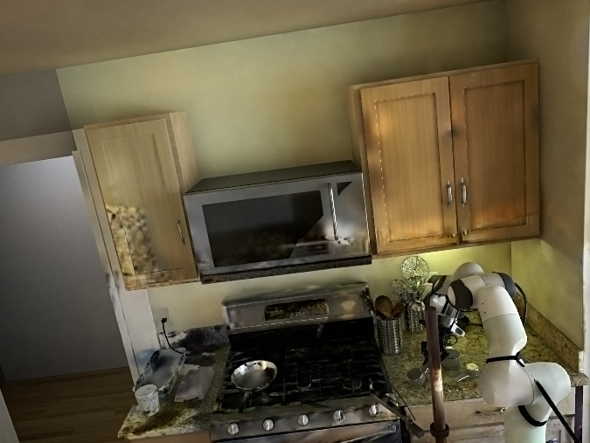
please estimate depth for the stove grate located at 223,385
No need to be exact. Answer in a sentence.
The camera is 2.1 m from the stove grate located at 223,385.

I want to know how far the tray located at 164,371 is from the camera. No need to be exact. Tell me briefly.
Roughly 2.3 m.

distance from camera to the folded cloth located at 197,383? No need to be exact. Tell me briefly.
About 2.1 m from the camera.

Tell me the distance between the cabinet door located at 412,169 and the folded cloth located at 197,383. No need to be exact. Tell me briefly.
Estimated: 1.4 m.

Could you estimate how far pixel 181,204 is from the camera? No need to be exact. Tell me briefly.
Depth: 2.0 m.

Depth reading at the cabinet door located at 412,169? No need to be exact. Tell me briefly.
Roughly 1.9 m from the viewpoint.

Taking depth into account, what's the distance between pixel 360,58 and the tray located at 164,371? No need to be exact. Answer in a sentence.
It's about 1.8 m.

